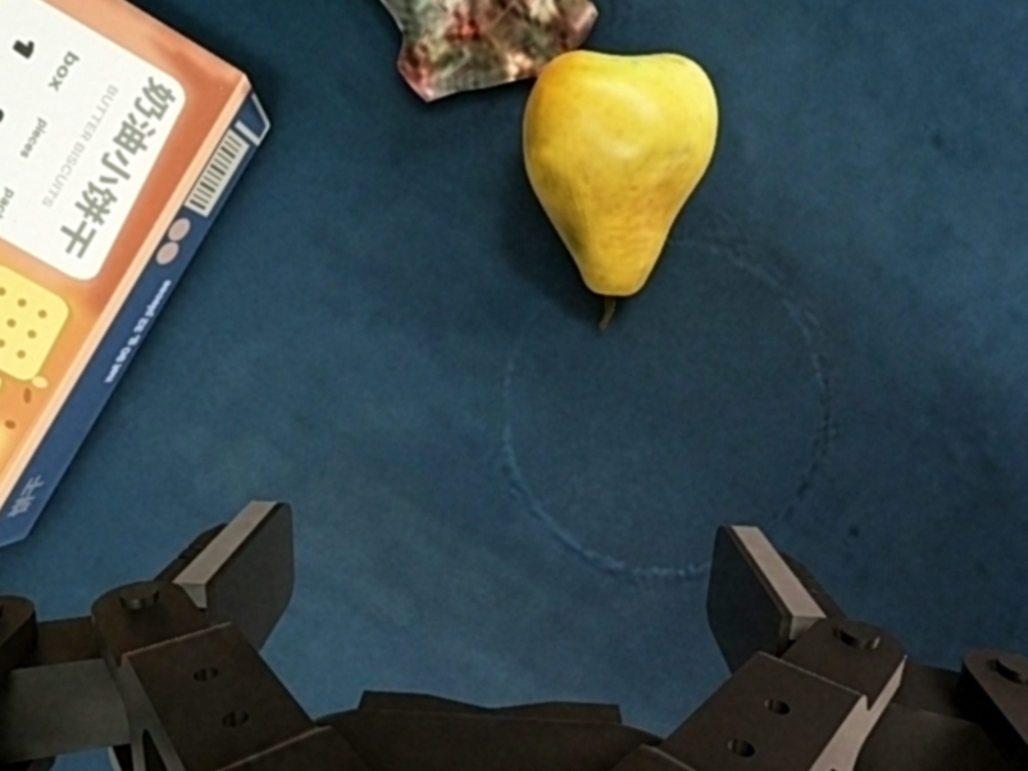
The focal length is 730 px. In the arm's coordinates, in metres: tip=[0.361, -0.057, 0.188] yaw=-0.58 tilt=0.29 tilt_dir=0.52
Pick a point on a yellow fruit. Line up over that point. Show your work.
Yellow fruit: pixel (623, 114)
Spot straight below the gripper: (455, 474)
Gap right in the picture ≈ 0.047 m
Gap up in the picture ≈ 0.135 m
Picture right, in the arm's axes = (cos(yaw), sin(yaw)) = (cos(-0.58), sin(-0.58)) = (0.836, -0.548)
Picture up, in the arm's axes = (-sin(yaw), cos(yaw)) = (0.548, 0.836)
Move = gap right × picture right + gap up × picture up = 0.047 × (0.836, -0.548) + 0.135 × (0.548, 0.836) = (0.113, 0.087) m
Target = tip + move = (0.361, -0.057) + (0.113, 0.087) = (0.474, 0.030) m
Distance to move = √(0.113² + 0.087²) = 0.143 m
Already lined up (within 0.02 m)? 0.143 ≥ 0.02, so no
